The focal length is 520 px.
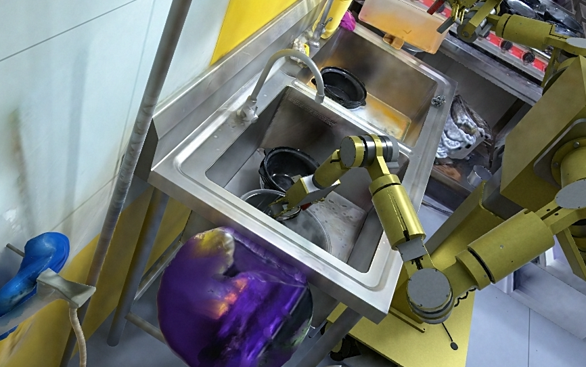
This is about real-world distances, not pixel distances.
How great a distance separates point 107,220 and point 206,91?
38.1 cm

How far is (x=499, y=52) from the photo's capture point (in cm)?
220.7

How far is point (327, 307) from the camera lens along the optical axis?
1.202 m

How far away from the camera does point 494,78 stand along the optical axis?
7.246 feet

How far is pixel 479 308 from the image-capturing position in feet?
7.660

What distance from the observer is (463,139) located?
250.1cm

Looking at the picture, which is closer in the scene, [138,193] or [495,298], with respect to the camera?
[138,193]

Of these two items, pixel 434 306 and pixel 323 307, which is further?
pixel 323 307

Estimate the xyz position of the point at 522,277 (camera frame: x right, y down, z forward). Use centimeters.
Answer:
(104.9, 42.9, 238.6)

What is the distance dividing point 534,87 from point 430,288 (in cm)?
163.7

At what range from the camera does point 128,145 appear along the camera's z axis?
2.530 ft

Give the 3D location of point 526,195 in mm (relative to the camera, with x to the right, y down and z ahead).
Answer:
(564, 29, 1261)

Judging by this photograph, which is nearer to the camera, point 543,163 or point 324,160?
point 543,163

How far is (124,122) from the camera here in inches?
35.65

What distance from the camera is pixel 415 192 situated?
136.3 cm

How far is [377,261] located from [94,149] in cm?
63.1

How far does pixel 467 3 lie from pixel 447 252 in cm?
75.4
